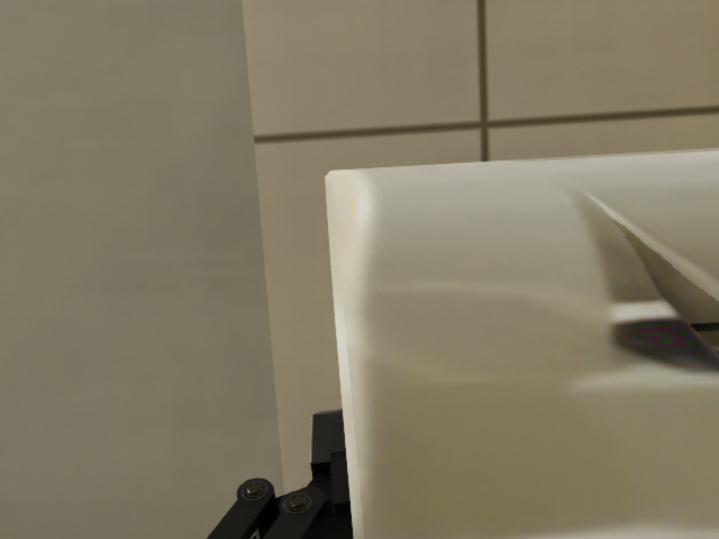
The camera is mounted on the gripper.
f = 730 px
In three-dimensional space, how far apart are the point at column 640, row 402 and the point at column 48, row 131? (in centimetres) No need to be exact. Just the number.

38

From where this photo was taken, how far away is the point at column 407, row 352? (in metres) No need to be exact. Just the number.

0.11

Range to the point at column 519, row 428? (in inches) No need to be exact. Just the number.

4

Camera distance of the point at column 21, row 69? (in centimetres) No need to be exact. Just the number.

40

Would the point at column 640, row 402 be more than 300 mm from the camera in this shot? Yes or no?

No.

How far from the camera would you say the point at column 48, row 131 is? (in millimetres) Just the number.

405

